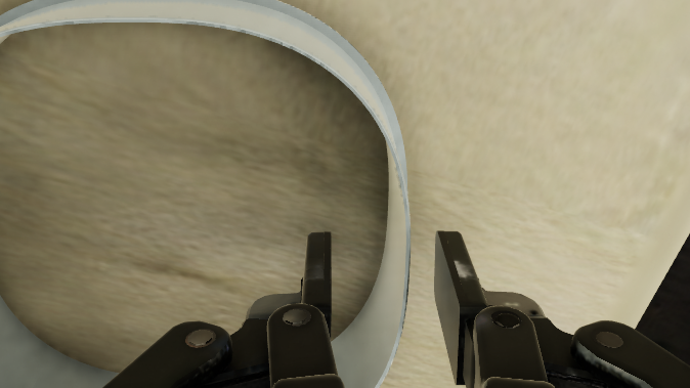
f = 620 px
What's the distance from the claw tips to the spot at pixel (561,132)? Tell me briefly.
Close to 6.8 centimeters.

how far in front of the tool tip is the spot at pixel (143,245), along the approach
Tell me briefly.
Looks like 2.0 centimeters.

Horizontal alignment with the spot at pixel (143,245) requires moving which way, left or right? Tell me briefly.
Left!

